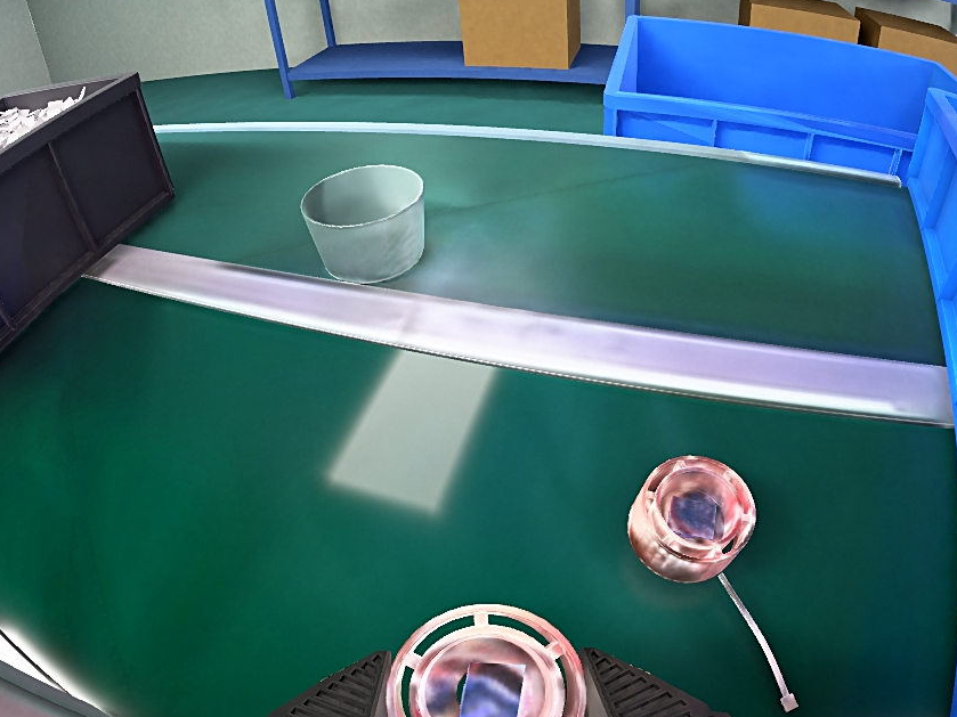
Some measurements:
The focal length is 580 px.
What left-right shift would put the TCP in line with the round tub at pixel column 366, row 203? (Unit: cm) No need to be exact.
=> 9 centimeters left, approximately.
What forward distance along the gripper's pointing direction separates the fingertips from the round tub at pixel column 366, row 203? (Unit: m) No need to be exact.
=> Around 0.31 meters to go.
